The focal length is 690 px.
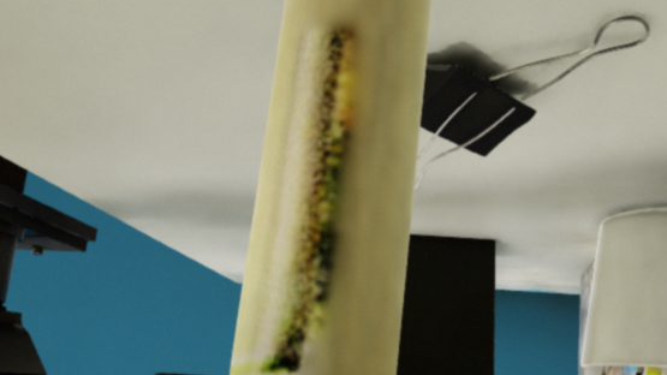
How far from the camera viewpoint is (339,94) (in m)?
0.13

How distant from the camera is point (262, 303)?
0.404 ft

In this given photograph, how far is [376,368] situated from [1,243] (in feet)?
1.58

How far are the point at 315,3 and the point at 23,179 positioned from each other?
50.4cm

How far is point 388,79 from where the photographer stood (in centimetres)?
13.0

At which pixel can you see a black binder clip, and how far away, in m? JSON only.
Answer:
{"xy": [454, 119], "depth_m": 0.261}

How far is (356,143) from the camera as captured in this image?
126 millimetres

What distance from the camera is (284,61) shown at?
135 mm

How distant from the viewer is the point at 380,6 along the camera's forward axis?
0.13 metres

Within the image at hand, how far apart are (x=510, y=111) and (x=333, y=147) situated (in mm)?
160

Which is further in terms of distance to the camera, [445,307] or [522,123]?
[445,307]

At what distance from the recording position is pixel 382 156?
0.417 feet

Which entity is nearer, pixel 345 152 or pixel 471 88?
pixel 345 152

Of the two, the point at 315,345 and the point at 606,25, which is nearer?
the point at 315,345

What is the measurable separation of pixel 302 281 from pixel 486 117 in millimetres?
165

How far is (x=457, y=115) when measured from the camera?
10.25 inches

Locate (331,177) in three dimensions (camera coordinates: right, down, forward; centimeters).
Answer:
(0.0, -0.2, 12.4)

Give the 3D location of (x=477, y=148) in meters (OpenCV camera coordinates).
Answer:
(0.059, -0.016, 0.280)
